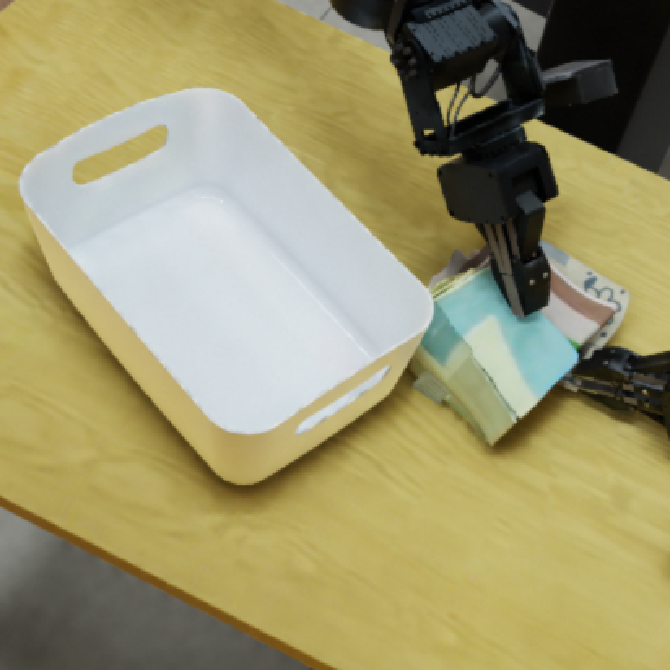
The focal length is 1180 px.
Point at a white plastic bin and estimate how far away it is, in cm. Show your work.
Position in the image: (241, 251)
Edges: (97, 120), (353, 419)
Size in the image = sqrt((353 - 97)^2 + (419 - 120)^2) = 394 px
Real size: about 31.9 cm
Distance from the camera = focal length * real size / size in the image = 1180 * 31.9 / 394 = 95.5 cm
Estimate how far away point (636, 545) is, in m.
0.952
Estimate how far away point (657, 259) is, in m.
1.145
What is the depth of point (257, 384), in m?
0.968
